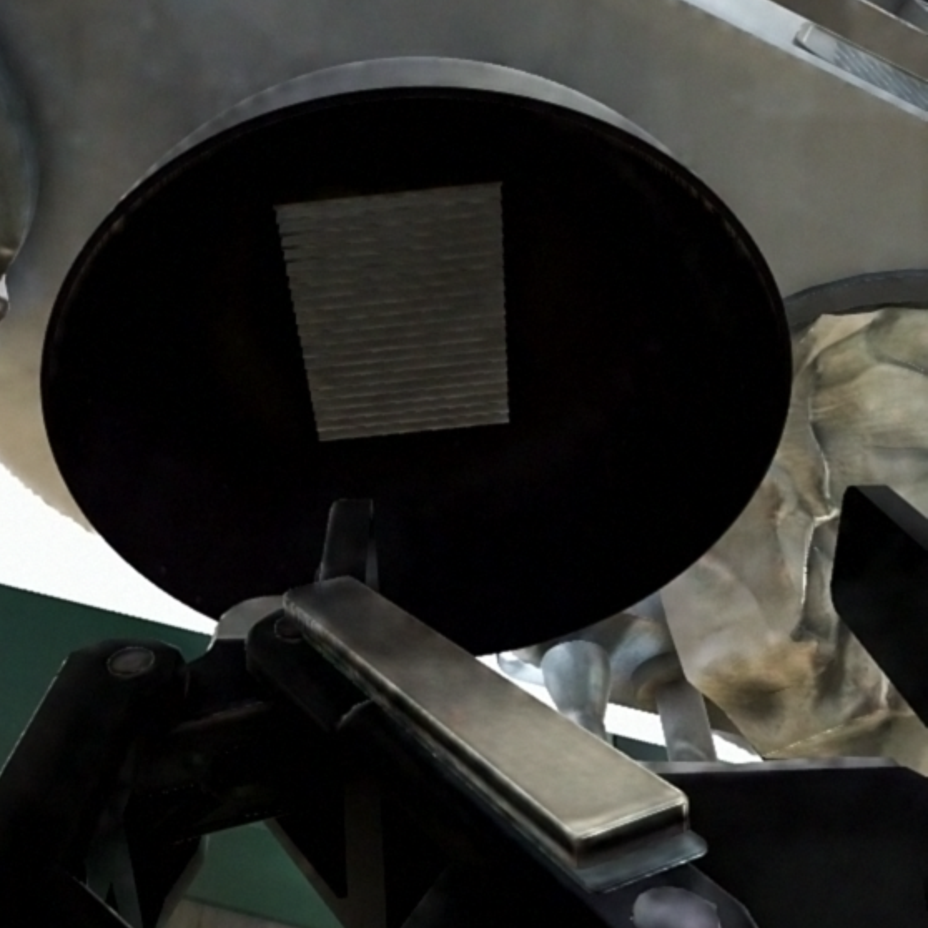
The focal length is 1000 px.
What would it take, sideways and vertically, for the arm to point at the grey ridged block @ x=356, y=265?
left: 0.045 metres, up: 0.024 metres
If you want to line up with the sink basin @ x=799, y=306, is it a left or a right move?
right
From the hand camera, give the point at x=765, y=125's vertical offset from the gripper centerline.
up: 0.057 metres
How far ahead, along the approach direction, is the sink basin from the gripper fingers?
~0.159 metres
How far ahead of the fingertips, in the direction they point, is the grey ridged block @ x=356, y=265?
~0.108 metres
